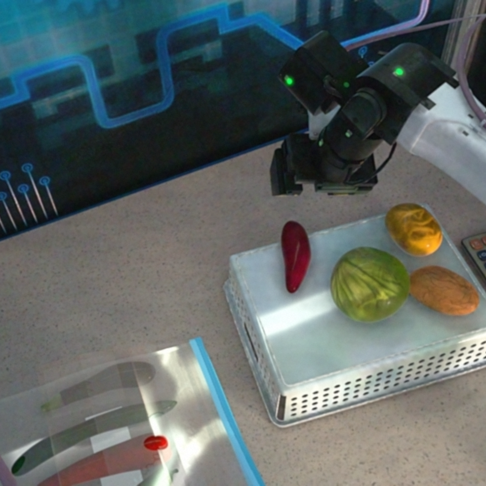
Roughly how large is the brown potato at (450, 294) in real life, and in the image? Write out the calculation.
Physical span ≈ 9.1 cm
Edges: (410, 274), (476, 307)
Span in the image = √((476 - 410)² + (307 - 274)²) = 74 px
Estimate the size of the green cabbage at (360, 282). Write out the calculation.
Physical span ≈ 9.8 cm
Edges: (331, 273), (406, 298)
Span in the image = √((406 - 331)² + (298 - 273)²) = 79 px
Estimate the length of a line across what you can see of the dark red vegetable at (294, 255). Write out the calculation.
Physical span ≈ 3.9 cm
Edges: (282, 257), (311, 254)
Span in the image = √((311 - 282)² + (257 - 254)²) = 29 px
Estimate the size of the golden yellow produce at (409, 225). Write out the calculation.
Physical span ≈ 8.4 cm
Edges: (391, 207), (435, 251)
Span in the image = √((435 - 391)² + (251 - 207)²) = 62 px
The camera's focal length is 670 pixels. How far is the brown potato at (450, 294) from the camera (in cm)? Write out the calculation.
Depth = focal length · physical span / span in the image = 670 · 9.1 / 74 = 82.4 cm
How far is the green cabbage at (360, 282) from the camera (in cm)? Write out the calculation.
Depth = focal length · physical span / span in the image = 670 · 9.8 / 79 = 83.1 cm
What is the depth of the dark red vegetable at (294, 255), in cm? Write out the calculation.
Depth = focal length · physical span / span in the image = 670 · 3.9 / 29 = 90.1 cm
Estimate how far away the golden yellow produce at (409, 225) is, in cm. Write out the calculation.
Depth = focal length · physical span / span in the image = 670 · 8.4 / 62 = 90.8 cm
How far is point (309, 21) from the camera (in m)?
1.070
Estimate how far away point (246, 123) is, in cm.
118.3
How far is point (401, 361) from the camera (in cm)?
85.3
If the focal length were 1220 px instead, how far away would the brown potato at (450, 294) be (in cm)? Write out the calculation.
Depth = focal length · physical span / span in the image = 1220 · 9.1 / 74 = 150.0 cm
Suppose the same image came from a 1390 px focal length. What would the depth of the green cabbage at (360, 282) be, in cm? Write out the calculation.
Depth = focal length · physical span / span in the image = 1390 · 9.8 / 79 = 172.4 cm
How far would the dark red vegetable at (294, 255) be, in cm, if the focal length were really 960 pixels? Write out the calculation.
Depth = focal length · physical span / span in the image = 960 · 3.9 / 29 = 129.1 cm
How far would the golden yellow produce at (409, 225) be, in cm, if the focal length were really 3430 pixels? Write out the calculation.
Depth = focal length · physical span / span in the image = 3430 · 8.4 / 62 = 464.7 cm
